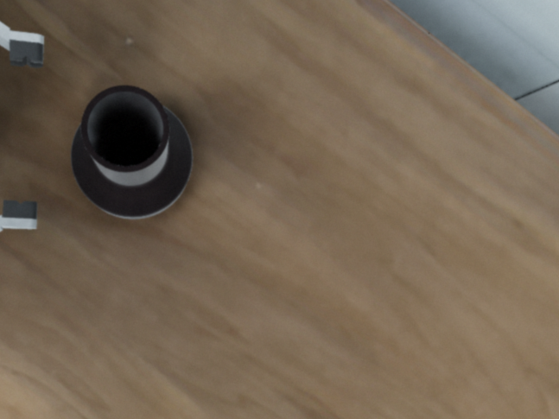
### The surface at (214, 417) is how far from the camera? Reply in plain English.
The range from the camera to the surface at (214, 417) is 479 mm.

### i need the depth for the surface at (111, 143)
Reply in plain English.
In camera coordinates, the surface at (111, 143) has a depth of 471 mm.

### What depth does the camera see the surface at (130, 110) at? Reply in plain English.
Seen from the camera, the surface at (130, 110) lies at a depth of 397 mm.

### Give an estimate of the distance between the surface at (446, 400) and the surface at (360, 337). Reply in plain English.
The surface at (360, 337) lies at a distance from the surface at (446, 400) of about 79 mm.

